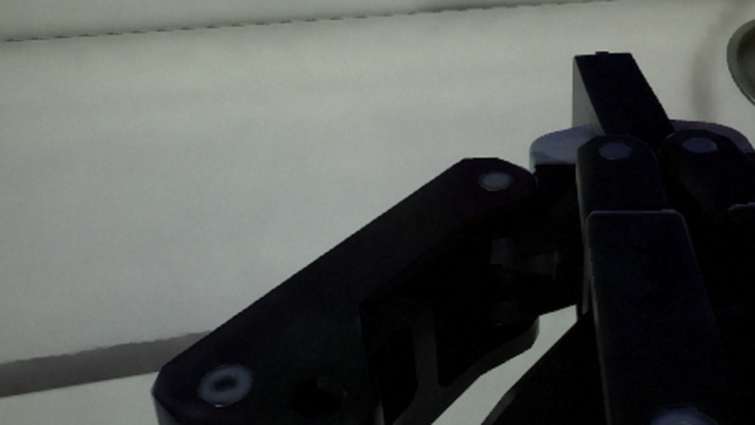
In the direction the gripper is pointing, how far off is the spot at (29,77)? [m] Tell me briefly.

0.129 m from the fingertips.

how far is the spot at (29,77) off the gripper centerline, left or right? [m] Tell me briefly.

0.169 m to the left.

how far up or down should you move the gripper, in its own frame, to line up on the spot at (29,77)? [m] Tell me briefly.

It's 0.046 m down in the gripper's frame.

